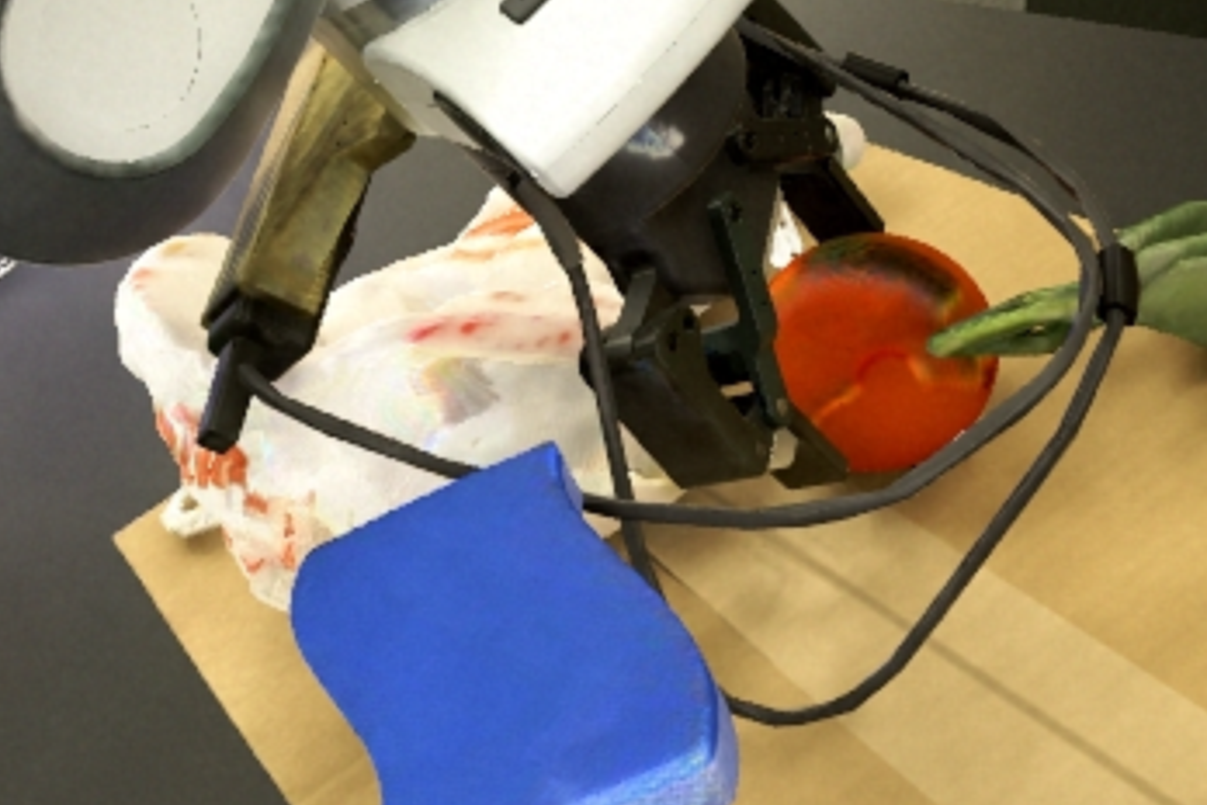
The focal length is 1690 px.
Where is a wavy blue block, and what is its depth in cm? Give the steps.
Location: (459, 633)
Edges: (368, 746), (669, 610)
Apparent size = sqrt((669 - 368)**2 + (746 - 610)**2) = 330 px
True size ~ 6.4 cm
Distance from the camera = focal length * true size / apparent size = 1690 * 6.4 / 330 = 32.8 cm
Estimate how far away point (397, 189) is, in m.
1.560
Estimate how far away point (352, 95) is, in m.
0.460
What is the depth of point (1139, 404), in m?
0.532
